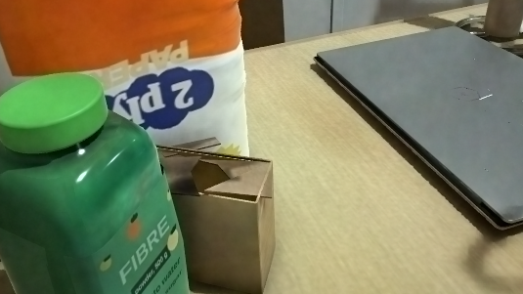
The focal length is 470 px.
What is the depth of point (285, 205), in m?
0.43
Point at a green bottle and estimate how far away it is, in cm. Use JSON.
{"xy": [88, 254], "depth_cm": 23.0}
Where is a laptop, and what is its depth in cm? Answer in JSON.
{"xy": [435, 98], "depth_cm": 53.3}
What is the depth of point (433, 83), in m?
0.56
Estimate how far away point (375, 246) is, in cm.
38.2
